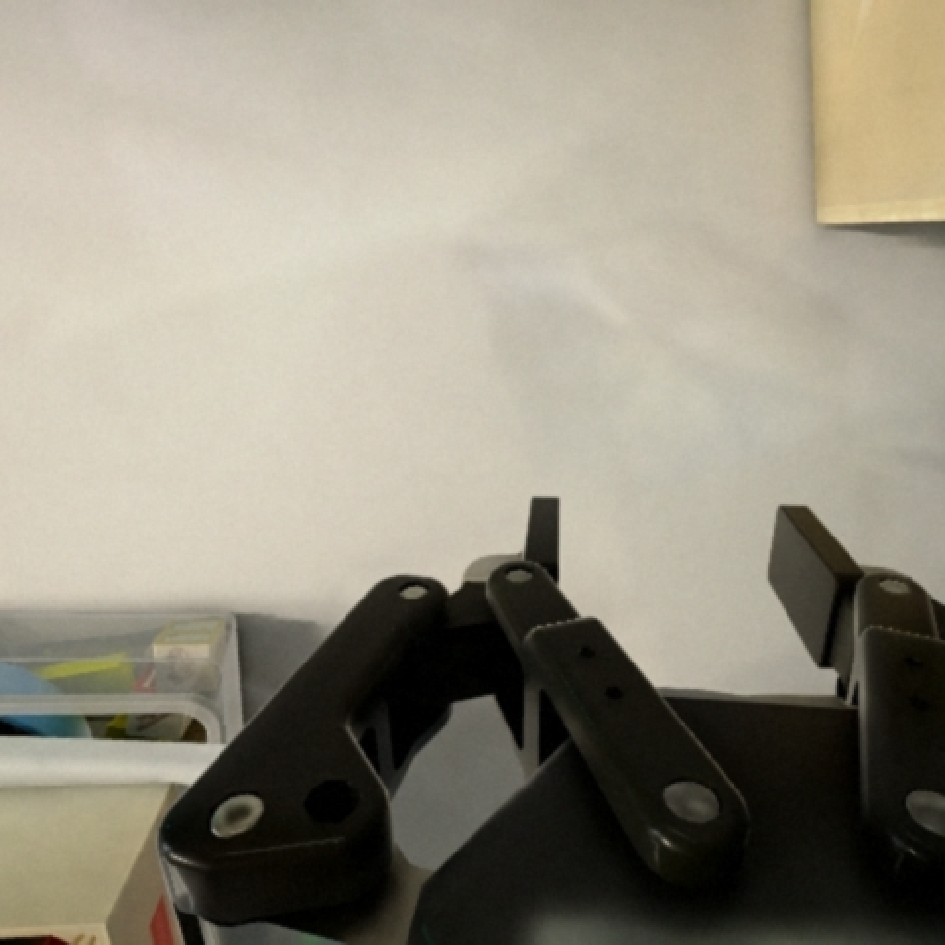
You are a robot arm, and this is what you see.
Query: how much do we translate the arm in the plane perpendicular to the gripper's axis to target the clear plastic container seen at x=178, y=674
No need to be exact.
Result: 21 cm left; 13 cm down
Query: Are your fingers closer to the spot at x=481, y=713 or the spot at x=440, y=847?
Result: the spot at x=481, y=713
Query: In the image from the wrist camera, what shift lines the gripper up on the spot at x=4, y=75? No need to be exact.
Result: 28 cm left; 14 cm up
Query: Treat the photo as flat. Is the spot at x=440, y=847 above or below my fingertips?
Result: below
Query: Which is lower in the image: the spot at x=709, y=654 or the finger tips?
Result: the spot at x=709, y=654
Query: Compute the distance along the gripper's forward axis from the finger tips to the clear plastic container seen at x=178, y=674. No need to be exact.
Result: 11 cm
